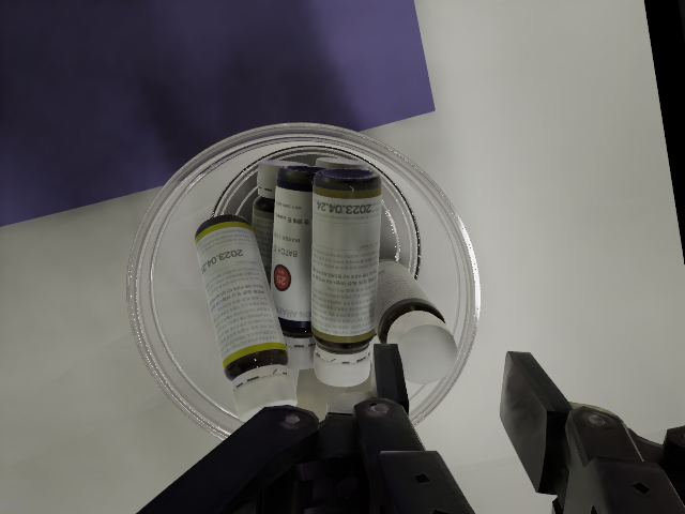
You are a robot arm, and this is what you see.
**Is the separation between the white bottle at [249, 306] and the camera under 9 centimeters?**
Nope.

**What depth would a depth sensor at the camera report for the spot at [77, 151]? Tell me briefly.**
It's about 24.4 centimeters away.

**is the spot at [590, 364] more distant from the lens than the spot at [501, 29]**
Yep.

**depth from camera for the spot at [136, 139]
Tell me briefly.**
I'd estimate 24.3 centimeters.

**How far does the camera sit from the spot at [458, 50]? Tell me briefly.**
It's 23.5 centimeters away.

